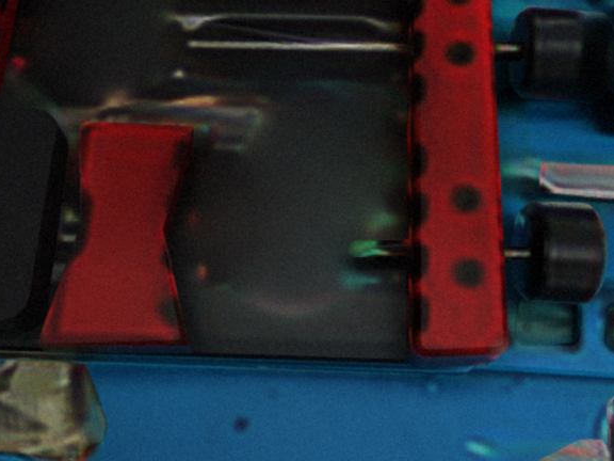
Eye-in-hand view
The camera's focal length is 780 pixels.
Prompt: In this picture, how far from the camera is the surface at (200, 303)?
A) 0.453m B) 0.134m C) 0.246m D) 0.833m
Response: B)

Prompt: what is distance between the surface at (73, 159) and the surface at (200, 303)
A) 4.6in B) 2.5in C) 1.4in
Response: C)

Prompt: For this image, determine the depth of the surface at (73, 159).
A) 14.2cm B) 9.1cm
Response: A)

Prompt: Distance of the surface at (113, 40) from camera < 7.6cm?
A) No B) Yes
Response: A)

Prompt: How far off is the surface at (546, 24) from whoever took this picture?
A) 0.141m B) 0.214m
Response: A)

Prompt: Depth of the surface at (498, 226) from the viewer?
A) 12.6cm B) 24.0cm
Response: A)

